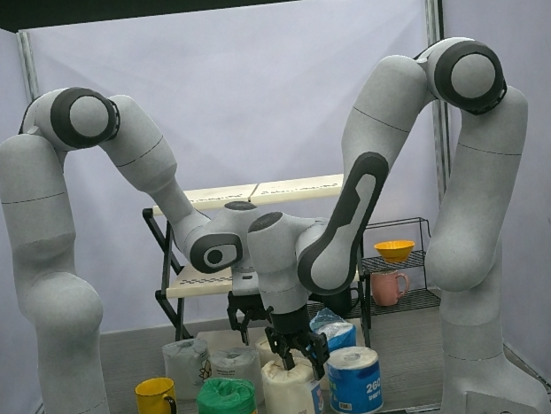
### Depth to the yellow-orange bowl near (x=389, y=253), please. Reply in plain English.
In camera coordinates, the yellow-orange bowl near (x=389, y=253) has a depth of 1.84 m.

### What's the camera's distance to pixel (x=180, y=199)? Reply in plain English.
Relative to the camera, pixel (x=180, y=199) sits at a depth of 1.34 m.

### For this photo, is pixel (x=384, y=355) or pixel (x=440, y=235) closer to the camera? Reply in plain English.
Of pixel (x=440, y=235) and pixel (x=384, y=355), the one nearer the lens is pixel (x=440, y=235).

### Roughly how far is the yellow-orange bowl near (x=389, y=253) from pixel (x=384, y=355) in the actual scene? Reply in plain English.
Measured point to point, the yellow-orange bowl near (x=389, y=253) and pixel (x=384, y=355) are 0.37 m apart.

